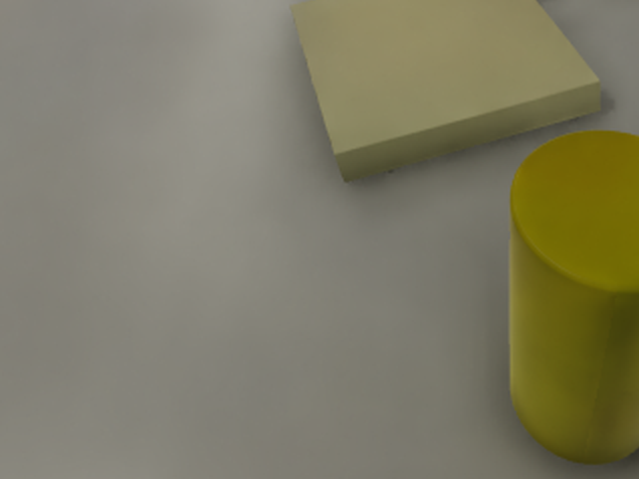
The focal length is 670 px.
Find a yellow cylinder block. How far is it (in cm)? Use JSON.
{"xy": [599, 258], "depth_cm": 8.8}
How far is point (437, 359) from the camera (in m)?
0.145
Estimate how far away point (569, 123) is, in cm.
19.2
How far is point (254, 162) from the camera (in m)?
0.195
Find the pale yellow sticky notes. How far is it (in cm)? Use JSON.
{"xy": [402, 97], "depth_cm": 19.0}
